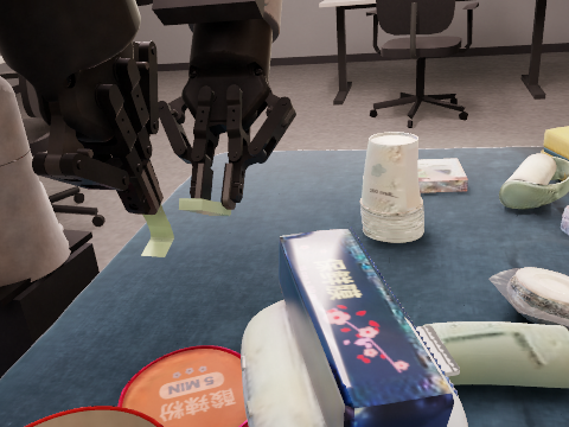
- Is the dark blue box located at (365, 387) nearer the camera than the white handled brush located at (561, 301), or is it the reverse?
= dark blue box
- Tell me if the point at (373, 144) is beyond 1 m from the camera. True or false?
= false
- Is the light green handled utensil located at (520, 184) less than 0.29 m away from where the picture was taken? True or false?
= false
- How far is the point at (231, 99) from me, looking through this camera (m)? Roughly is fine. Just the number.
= 0.50
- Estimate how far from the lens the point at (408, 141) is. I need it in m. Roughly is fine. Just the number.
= 0.66
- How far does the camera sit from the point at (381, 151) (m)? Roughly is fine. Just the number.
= 0.65
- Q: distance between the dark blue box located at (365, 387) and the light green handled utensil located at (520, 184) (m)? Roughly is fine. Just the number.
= 0.55
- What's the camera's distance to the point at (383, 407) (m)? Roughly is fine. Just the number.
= 0.24
